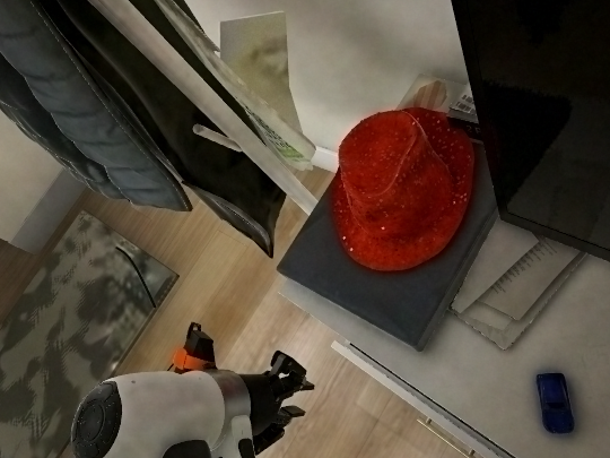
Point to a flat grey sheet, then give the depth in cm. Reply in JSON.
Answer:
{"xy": [502, 338], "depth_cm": 62.8}

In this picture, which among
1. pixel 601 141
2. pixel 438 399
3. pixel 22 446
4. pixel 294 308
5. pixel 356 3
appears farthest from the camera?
pixel 22 446

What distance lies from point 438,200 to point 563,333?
0.23 meters

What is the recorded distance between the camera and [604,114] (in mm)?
391

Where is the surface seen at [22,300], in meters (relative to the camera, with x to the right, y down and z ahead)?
(-1.255, 0.316, 2.152)

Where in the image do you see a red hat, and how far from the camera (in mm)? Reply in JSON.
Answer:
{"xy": [390, 205], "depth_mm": 657}

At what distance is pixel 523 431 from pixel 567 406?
0.196 ft

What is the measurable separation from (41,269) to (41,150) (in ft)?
1.73

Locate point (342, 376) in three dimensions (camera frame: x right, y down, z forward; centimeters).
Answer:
(10.5, 40.9, 134.9)

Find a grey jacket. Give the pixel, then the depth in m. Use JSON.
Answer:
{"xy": [40, 98], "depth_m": 0.675}

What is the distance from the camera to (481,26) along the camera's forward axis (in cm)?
39.1

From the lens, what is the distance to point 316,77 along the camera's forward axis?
116.8 cm

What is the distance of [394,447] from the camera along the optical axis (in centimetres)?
120.6

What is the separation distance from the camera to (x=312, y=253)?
2.570 feet

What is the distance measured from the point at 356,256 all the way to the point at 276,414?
0.25 metres

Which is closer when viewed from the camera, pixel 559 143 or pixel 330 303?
pixel 559 143

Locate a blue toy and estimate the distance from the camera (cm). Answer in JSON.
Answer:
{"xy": [558, 411], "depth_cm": 55.7}

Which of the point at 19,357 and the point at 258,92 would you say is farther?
the point at 19,357

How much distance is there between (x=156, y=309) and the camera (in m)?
1.77

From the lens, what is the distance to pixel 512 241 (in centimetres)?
65.0

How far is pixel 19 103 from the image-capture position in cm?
71.6
